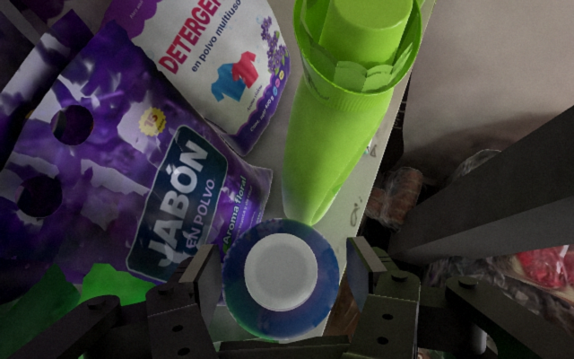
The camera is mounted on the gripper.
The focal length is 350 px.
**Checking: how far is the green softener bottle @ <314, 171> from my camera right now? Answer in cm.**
23.4 cm

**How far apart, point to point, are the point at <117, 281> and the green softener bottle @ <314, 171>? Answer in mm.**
132 mm

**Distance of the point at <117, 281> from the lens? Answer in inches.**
6.8 in

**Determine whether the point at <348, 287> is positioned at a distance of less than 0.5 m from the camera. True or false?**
false

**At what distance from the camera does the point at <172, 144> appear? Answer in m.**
0.297 m

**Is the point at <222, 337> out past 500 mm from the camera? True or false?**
false

